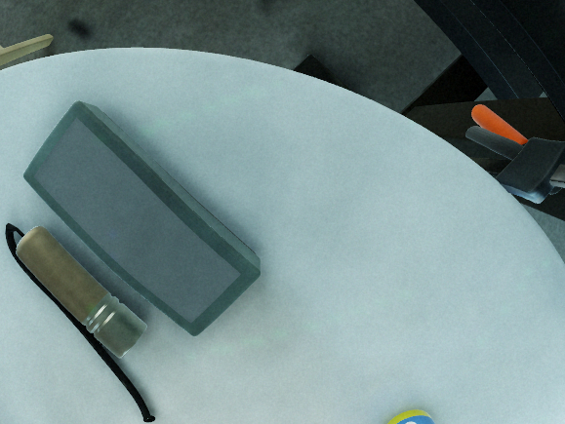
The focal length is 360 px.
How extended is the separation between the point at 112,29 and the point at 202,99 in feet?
2.930

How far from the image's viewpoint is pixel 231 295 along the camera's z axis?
166mm

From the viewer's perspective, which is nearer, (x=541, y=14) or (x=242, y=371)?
(x=541, y=14)

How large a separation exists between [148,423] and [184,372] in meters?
0.061

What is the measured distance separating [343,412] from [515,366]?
140 millimetres

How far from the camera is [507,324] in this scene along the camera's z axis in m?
0.210

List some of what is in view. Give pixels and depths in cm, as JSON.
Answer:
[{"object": "brown torch", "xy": [92, 297], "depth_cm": 17.3}, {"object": "grey rectangular block", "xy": [141, 202], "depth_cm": 15.6}]

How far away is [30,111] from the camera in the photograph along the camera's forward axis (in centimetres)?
17.3

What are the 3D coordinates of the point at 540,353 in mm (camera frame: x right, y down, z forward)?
(205, 113, 218)

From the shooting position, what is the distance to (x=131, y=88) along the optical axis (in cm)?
17.4

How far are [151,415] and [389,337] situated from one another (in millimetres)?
169

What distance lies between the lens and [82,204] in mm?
154

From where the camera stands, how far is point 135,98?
0.175m

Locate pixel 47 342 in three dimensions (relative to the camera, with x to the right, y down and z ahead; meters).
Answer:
(-0.164, 0.091, 0.201)

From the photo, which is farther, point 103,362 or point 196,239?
point 103,362

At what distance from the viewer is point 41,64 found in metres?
0.168

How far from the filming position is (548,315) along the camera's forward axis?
0.212 meters

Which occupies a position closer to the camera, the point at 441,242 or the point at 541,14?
the point at 541,14
